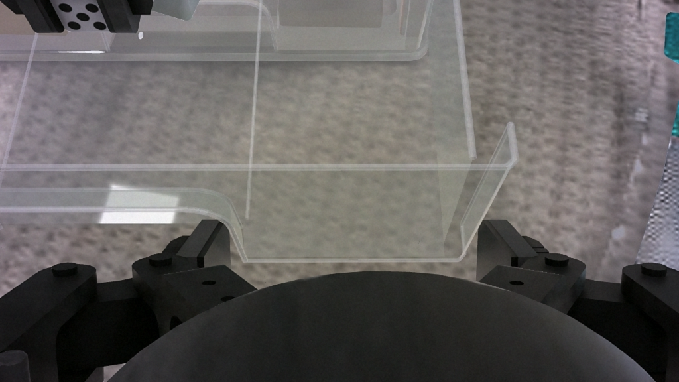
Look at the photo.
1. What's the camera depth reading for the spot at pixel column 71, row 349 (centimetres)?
approx. 14.0 centimeters
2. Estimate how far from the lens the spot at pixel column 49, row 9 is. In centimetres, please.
approx. 19.4 centimeters
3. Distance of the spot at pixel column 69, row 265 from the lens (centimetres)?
approx. 14.3 centimeters
